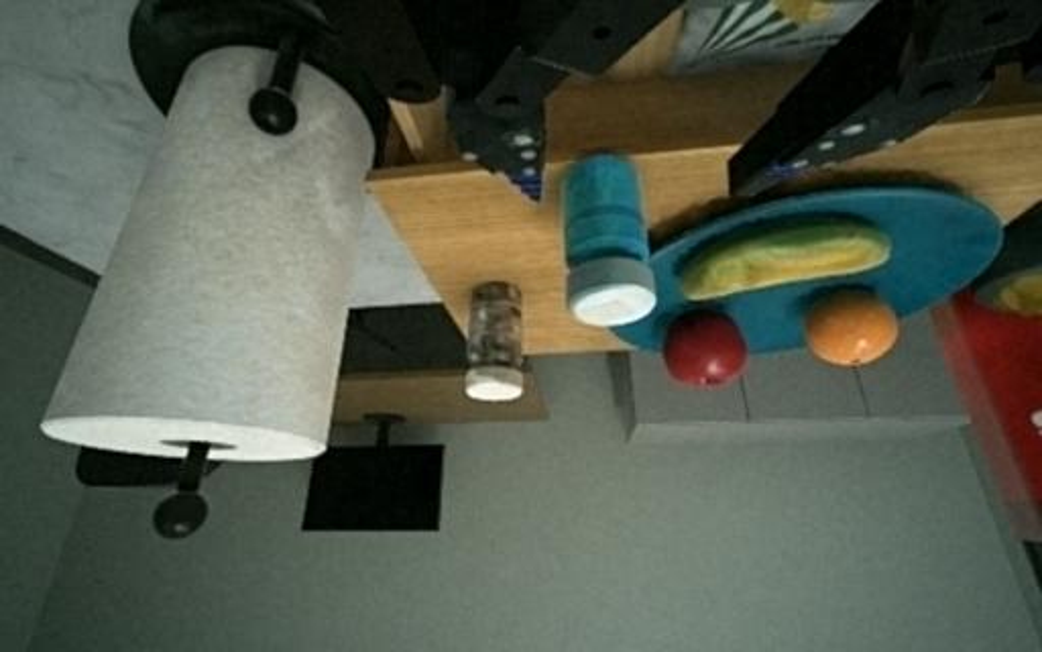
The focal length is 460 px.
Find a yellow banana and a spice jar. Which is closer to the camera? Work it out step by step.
Yellow banana: pixel (762, 247), depth ≈ 27.4 cm
Spice jar: pixel (491, 343), depth ≈ 34.7 cm
Comparison: 27.4 < 34.7
Answer: yellow banana
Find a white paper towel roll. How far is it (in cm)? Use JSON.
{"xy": [251, 237], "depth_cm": 27.7}
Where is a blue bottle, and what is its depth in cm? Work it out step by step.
Location: (603, 194)
Edge pixels: (562, 215), (643, 206)
Size in the image = sqrt((643 - 562)^2 + (215 - 206)^2) = 81 px
Physical size ≈ 4.2 cm
Distance = focal length * physical size / size in the image = 460 * 4.2 / 81 = 23.9 cm
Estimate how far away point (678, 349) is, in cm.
39.0
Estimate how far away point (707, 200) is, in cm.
27.9
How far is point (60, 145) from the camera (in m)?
0.431
